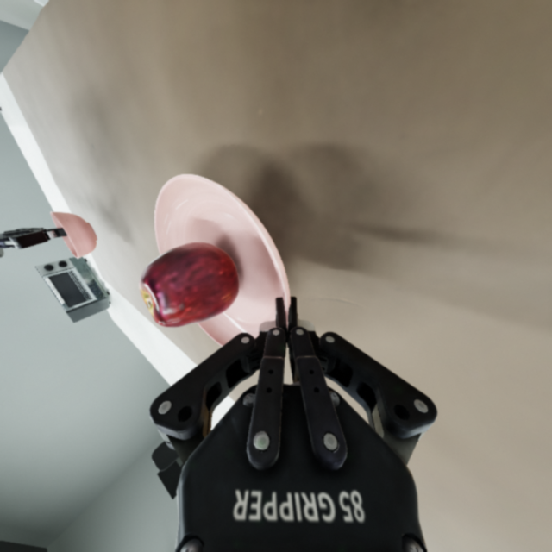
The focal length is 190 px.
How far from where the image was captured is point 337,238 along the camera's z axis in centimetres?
18.0

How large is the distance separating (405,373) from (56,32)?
2.437ft

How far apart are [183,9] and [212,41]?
0.047 metres

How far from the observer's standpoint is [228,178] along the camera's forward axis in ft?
0.751

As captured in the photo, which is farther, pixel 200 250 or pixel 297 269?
pixel 297 269

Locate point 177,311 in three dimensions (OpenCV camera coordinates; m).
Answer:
(-0.078, 0.028, 0.148)

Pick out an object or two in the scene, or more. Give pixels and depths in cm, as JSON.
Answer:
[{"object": "oven", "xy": [65, 274], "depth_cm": 101.1}, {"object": "dark red apple", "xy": [202, 268], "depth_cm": 15.5}, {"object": "pink bowl", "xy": [84, 232], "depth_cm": 47.1}]

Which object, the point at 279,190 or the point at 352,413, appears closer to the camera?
the point at 352,413

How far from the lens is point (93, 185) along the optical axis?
52.2 cm

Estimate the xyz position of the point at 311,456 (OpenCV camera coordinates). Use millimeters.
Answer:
(13, 66, 69)

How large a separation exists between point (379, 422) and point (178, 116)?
13.82 inches

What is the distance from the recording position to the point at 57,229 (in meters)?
0.500

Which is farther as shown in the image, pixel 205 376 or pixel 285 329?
pixel 285 329

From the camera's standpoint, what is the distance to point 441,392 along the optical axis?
0.182 m

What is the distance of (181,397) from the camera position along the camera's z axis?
0.085 metres

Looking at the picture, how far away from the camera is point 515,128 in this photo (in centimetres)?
10.1

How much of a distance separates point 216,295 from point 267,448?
0.119 m

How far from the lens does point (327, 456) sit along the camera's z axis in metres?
0.064
